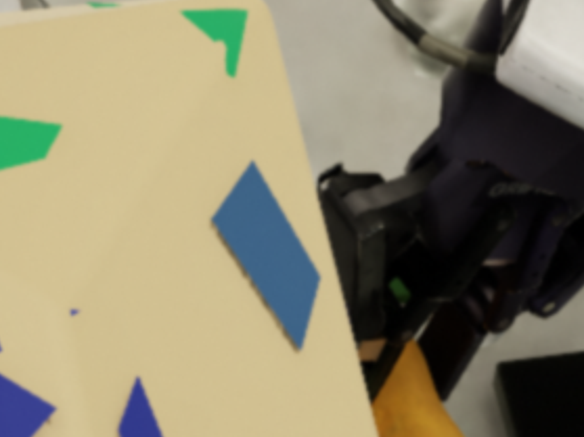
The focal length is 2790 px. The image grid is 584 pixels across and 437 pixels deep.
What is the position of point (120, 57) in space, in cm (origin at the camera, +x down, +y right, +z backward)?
(-3.4, -3.6, -58.7)

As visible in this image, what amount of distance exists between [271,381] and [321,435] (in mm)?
15

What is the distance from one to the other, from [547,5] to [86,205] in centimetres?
32.0

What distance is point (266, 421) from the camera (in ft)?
1.751

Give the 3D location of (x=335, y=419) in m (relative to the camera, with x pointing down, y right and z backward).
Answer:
(0.040, 0.009, -0.554)

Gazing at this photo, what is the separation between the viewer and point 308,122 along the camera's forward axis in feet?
6.771

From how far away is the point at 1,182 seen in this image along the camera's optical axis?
53.1 cm

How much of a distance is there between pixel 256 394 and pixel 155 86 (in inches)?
3.11

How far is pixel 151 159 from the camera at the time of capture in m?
0.556

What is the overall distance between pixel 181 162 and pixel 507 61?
0.899ft

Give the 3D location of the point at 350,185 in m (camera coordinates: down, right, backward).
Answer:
(-0.011, 0.019, -0.911)

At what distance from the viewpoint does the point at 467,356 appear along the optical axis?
39.06 inches

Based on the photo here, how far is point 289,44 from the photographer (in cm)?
210.8

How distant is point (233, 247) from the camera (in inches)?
21.96

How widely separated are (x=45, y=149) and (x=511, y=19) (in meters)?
0.326

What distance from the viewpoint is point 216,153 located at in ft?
1.891

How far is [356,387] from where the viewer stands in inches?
22.34

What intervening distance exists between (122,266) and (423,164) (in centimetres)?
40.2
